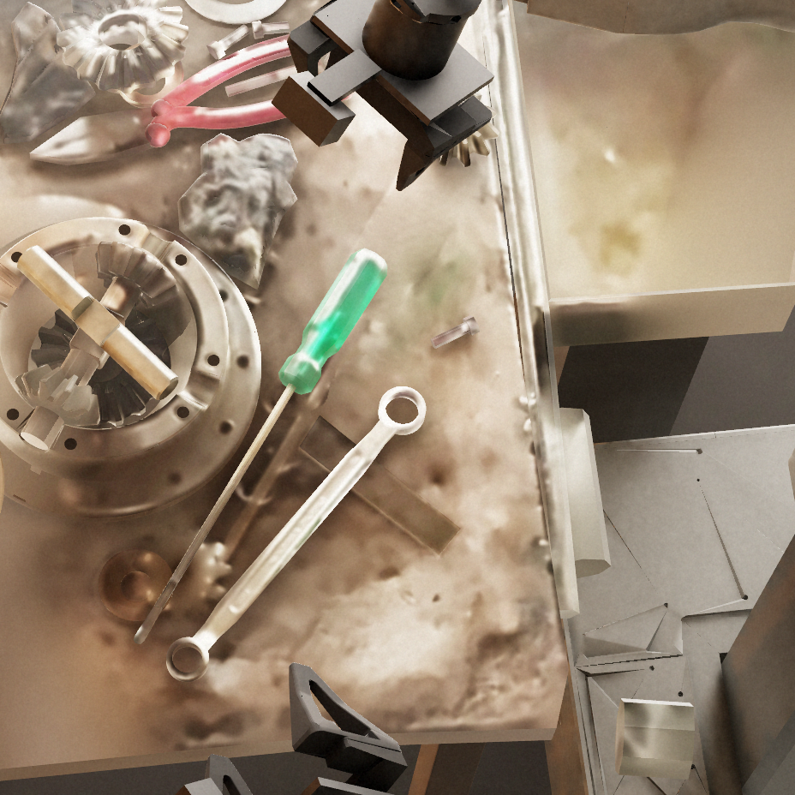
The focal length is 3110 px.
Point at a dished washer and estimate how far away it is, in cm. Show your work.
Position in the image: (113, 600)
Edge pixels: (112, 613), (149, 550)
Size in the image = √((149 - 112)² + (613 - 550)²) = 73 px
Actual size ≈ 4.8 cm
Depth = focal length × actual size / size in the image = 3110 × 4.8 / 73 = 204.5 cm
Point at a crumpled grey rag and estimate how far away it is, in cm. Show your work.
Position in the image: (247, 214)
Edge pixels: (196, 180), (281, 218)
Size in the image = √((281 - 196)² + (218 - 180)²) = 93 px
Actual size ≈ 6.3 cm
Depth = focal length × actual size / size in the image = 3110 × 6.3 / 93 = 210.7 cm
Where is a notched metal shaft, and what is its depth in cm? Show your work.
Position in the image: (52, 273)
Edge pixels: (23, 252), (171, 392)
Size in the image = √((171 - 23)² + (392 - 252)²) = 204 px
Actual size ≈ 13.4 cm
Depth = focal length × actual size / size in the image = 3110 × 13.4 / 204 = 204.3 cm
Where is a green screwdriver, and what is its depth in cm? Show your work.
Position in the image: (355, 301)
Edge pixels: (133, 639), (376, 253)
Size in the image = √((376 - 133)² + (639 - 253)²) = 456 px
Actual size ≈ 30.6 cm
Depth = focal length × actual size / size in the image = 3110 × 30.6 / 456 = 208.7 cm
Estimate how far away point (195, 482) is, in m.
2.021
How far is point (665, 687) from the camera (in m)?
2.491
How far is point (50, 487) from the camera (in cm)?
201.2
